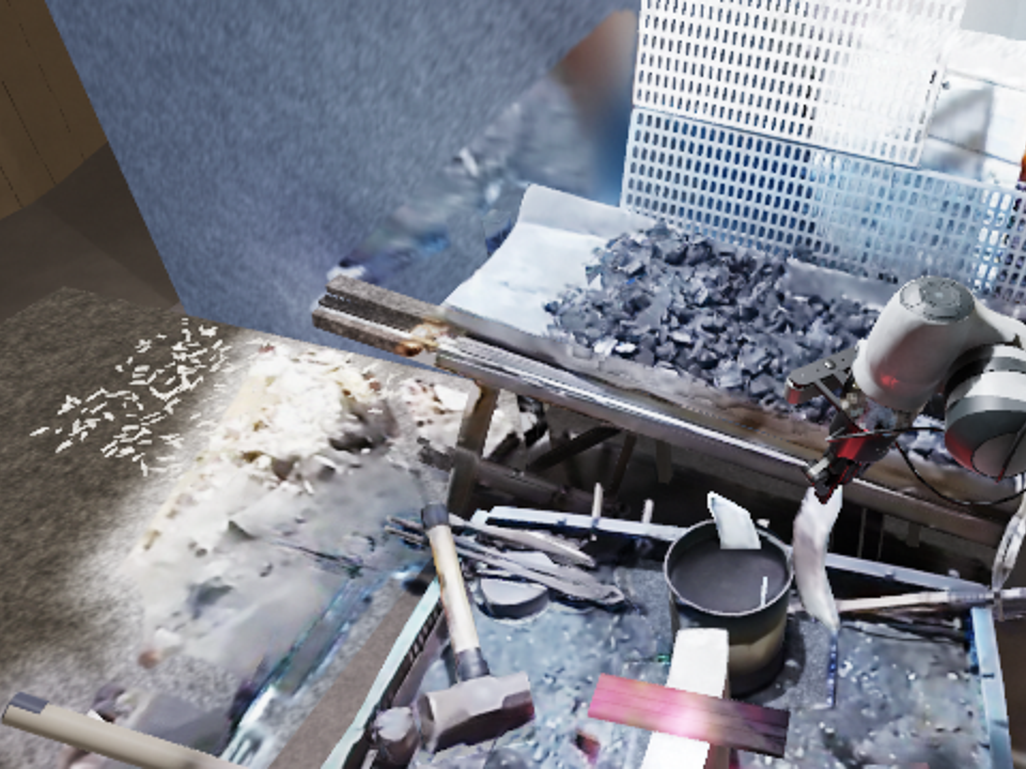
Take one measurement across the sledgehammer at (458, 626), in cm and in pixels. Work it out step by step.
True span ~ 42.6 cm
Endpoints: (434, 502), (482, 743)
Apparent span = sqrt((482 - 434)**2 + (743 - 502)**2) = 246 px
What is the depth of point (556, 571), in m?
1.644
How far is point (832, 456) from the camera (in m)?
1.079
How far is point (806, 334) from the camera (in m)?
1.818
